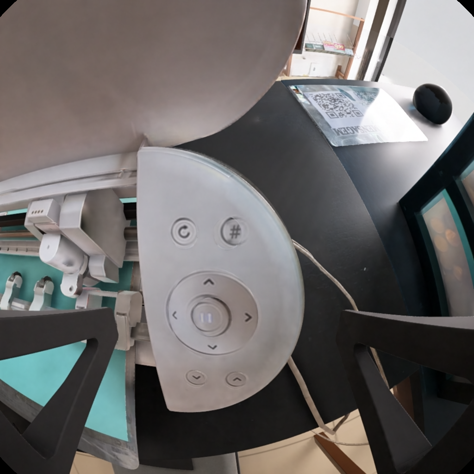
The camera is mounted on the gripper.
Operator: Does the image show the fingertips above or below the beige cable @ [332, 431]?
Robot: above
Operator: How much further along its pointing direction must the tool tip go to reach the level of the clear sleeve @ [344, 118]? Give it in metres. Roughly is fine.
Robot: 0.22 m
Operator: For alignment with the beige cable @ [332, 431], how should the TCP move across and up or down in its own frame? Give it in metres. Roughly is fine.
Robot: right by 0.09 m, then down by 0.14 m
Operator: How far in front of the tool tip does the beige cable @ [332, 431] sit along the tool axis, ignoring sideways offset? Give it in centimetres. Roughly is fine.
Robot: 3 cm
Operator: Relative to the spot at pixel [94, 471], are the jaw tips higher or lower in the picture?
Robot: higher
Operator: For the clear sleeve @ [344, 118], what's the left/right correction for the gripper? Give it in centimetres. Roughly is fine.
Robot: right by 16 cm
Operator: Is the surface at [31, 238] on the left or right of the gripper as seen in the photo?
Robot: left
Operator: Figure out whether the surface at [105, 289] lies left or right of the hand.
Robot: left
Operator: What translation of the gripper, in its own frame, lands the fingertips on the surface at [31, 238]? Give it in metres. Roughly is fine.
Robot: left by 0.18 m, then up by 0.02 m, then forward by 0.07 m
